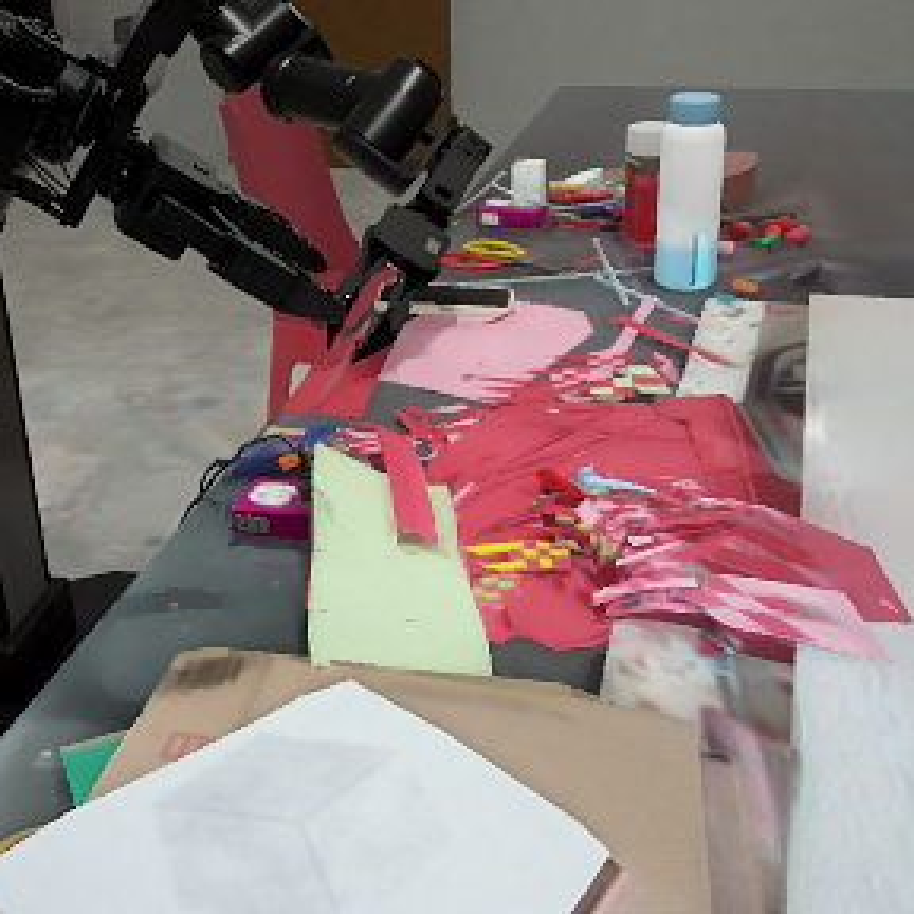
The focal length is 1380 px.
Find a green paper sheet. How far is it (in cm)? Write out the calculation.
Pixel: (382, 604)
Endpoints: (311, 556), (463, 563)
Size in pixels = √((463 − 311)² + (563 − 556)²) = 152 px
Physical size ≈ 12.8 cm
Depth = focal length × physical size ÷ size in pixels = 1380 × 12.8 ÷ 152 = 116.2 cm
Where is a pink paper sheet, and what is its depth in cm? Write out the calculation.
Pixel: (439, 363)
Endpoints: (384, 366), (586, 339)
Size in pixels = √((586 − 384)² + (366 − 339)²) = 204 px
Physical size ≈ 24.3 cm
Depth = focal length × physical size ÷ size in pixels = 1380 × 24.3 ÷ 204 = 164.4 cm
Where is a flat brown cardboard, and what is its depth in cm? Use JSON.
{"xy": [620, 750], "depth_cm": 88.1}
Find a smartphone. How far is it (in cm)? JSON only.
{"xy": [477, 296], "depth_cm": 171.3}
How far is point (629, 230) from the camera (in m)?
1.947
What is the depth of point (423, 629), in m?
1.044
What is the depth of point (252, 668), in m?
0.981
